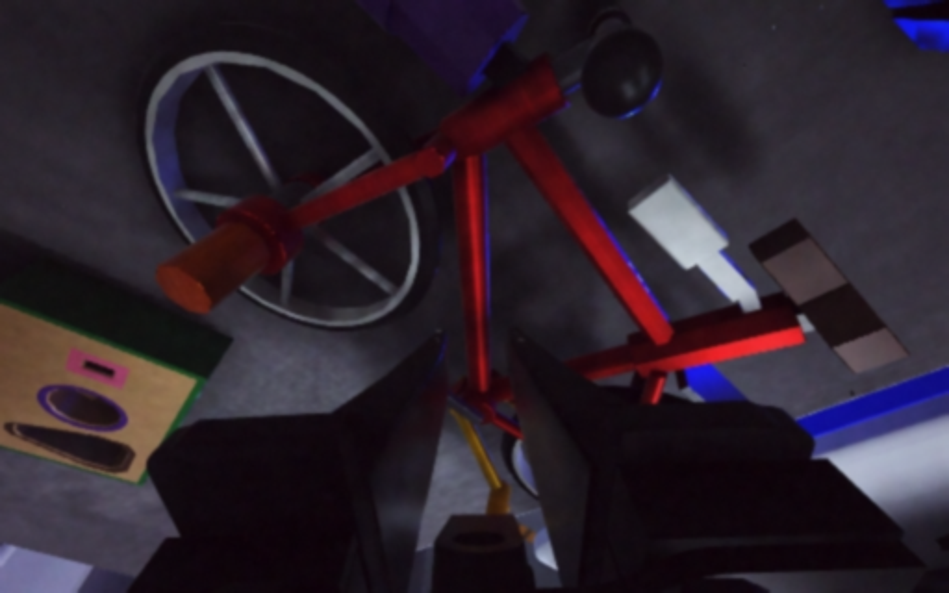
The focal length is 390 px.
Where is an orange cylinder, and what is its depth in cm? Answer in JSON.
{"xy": [186, 278], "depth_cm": 9.1}
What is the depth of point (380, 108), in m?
0.097
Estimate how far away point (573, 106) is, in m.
0.122
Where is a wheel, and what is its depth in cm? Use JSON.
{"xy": [201, 56], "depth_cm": 9.8}
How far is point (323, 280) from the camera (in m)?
0.162
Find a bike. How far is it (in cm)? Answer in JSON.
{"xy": [618, 91], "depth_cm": 5.0}
